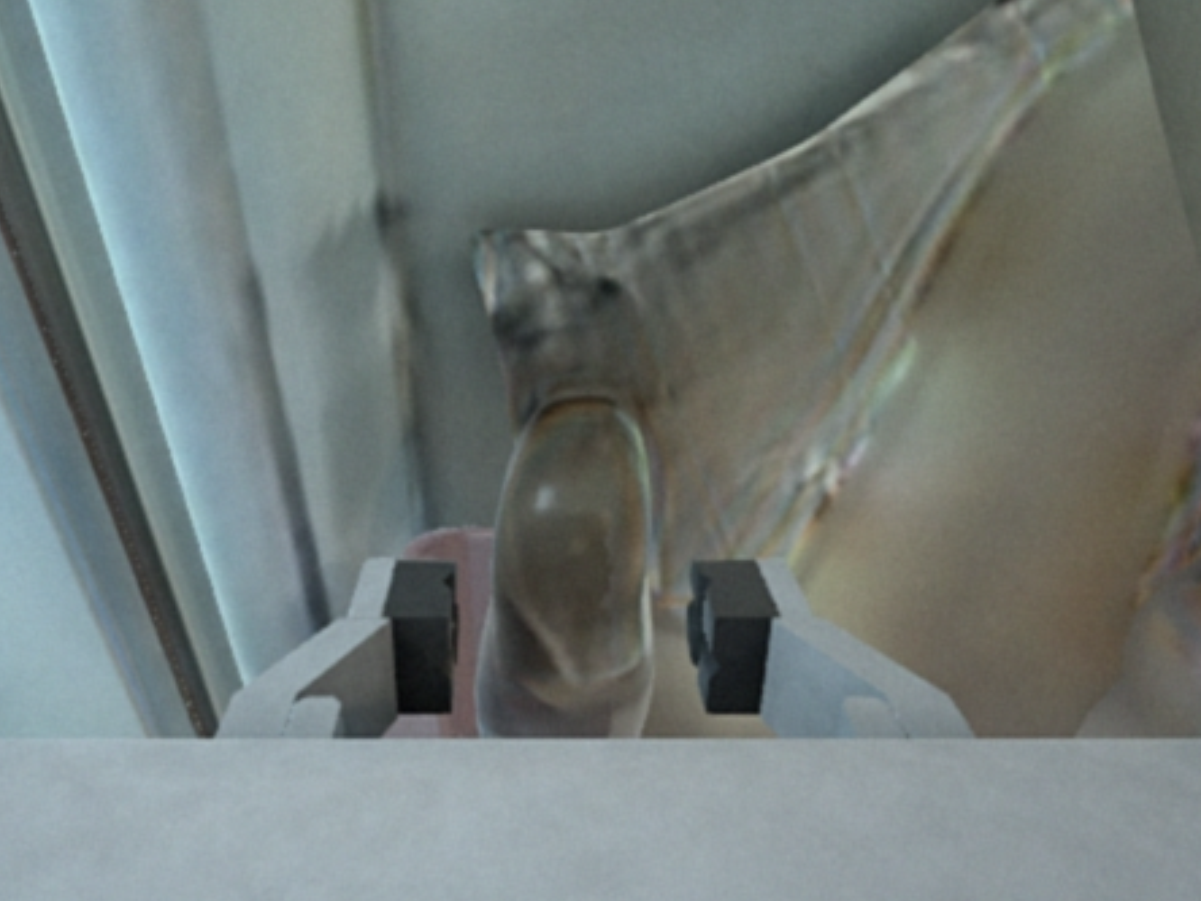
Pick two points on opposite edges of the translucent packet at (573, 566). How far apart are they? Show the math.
Actual size ≈ 2.6 cm
Endpoints: (489, 566), (645, 566)
Apparent size = 645 − 489 = 156 px
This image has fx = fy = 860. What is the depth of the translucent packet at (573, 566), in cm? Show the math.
Distance = focal length × actual size ÷ apparent size = 860 × 2.6 ÷ 156 = 14.3 cm
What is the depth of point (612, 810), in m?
0.081
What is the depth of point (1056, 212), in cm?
14.2
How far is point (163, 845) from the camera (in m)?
0.078
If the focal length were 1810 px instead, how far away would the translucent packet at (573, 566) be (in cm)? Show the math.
Distance = focal length × actual size ÷ apparent size = 1810 × 2.6 ÷ 156 = 30.2 cm
